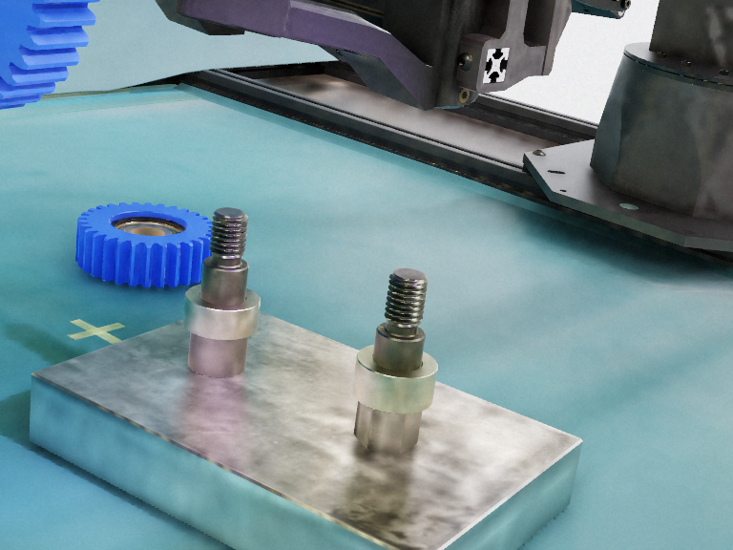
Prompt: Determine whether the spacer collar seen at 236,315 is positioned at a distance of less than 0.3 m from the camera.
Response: No

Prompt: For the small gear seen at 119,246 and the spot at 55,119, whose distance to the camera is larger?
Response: spot at 55,119

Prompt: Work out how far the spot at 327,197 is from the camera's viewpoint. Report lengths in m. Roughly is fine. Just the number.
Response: 0.70

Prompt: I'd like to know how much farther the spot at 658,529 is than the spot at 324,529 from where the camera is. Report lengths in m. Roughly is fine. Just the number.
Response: 0.06

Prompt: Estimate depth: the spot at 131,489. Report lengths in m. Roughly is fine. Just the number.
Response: 0.37

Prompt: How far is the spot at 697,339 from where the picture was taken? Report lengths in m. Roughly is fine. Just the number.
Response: 0.56

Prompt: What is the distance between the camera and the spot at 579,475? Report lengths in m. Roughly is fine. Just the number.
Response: 0.42

